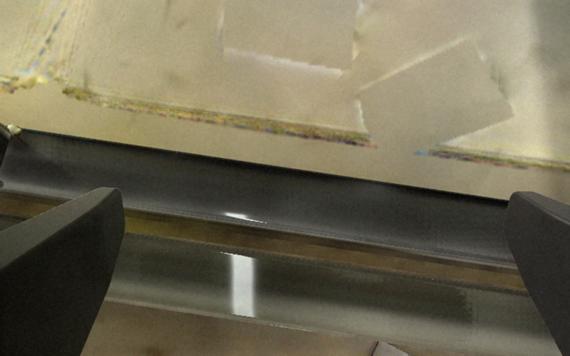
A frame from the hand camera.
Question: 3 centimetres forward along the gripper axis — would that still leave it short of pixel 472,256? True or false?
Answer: True

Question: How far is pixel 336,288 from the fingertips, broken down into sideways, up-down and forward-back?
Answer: Right by 1.1 centimetres, down by 4.9 centimetres, forward by 3.5 centimetres

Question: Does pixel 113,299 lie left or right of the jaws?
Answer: Left

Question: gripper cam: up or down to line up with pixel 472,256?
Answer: Down

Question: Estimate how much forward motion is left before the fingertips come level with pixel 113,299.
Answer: 3.4 centimetres

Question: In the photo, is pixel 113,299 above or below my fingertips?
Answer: Below

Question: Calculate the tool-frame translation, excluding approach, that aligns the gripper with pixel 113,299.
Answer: Left by 6.3 centimetres, down by 5.2 centimetres

